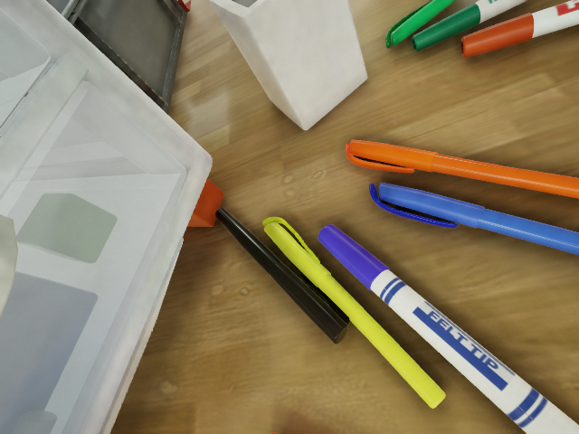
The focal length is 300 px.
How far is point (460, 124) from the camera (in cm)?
18.9
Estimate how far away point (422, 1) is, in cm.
25.8
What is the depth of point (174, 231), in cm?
16.6
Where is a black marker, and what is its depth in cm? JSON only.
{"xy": [262, 253], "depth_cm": 19.5}
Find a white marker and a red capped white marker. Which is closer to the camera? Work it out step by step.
White marker: pixel (401, 301), depth ~ 14.3 cm
Red capped white marker: pixel (550, 19), depth ~ 18.1 cm
Compare the depths: 14.3 < 18.1
Answer: white marker
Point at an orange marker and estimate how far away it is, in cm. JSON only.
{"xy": [474, 170], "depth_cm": 16.2}
